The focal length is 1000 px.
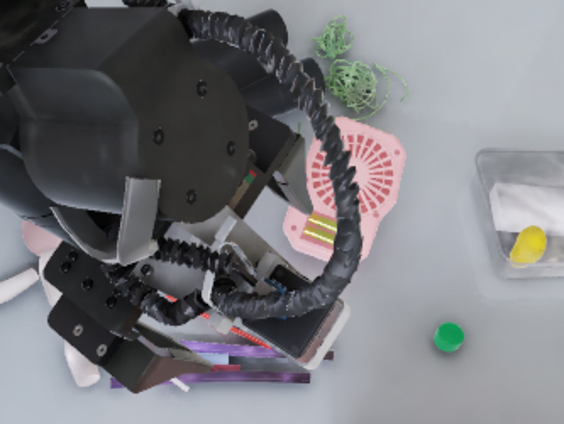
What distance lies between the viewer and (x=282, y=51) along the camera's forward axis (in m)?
0.321

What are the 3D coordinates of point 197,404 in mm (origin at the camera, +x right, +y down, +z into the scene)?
(-61, 140, 736)

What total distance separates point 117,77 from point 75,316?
20.1cm

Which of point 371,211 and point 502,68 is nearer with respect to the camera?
point 371,211

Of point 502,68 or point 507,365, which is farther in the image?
point 502,68

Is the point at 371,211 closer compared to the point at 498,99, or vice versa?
the point at 371,211

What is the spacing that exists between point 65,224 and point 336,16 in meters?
0.632

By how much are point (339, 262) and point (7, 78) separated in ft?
0.418

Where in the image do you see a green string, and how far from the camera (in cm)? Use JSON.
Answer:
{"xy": [353, 97], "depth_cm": 90.5}

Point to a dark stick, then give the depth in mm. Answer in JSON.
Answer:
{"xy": [249, 377], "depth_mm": 745}

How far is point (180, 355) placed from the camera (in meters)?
0.492

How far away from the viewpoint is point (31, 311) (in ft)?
2.480

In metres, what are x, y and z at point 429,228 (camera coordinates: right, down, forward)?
(0.127, 0.014, 0.857)

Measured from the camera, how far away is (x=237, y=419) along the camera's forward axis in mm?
734

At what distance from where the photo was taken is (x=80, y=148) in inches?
13.44

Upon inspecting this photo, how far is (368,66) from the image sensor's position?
92.8 centimetres

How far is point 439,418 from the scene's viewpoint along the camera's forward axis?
2.494 ft

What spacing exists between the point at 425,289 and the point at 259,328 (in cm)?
43.9

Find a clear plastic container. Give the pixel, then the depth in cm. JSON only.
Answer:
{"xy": [508, 270], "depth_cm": 82.5}

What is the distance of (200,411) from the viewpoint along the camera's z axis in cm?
73.4
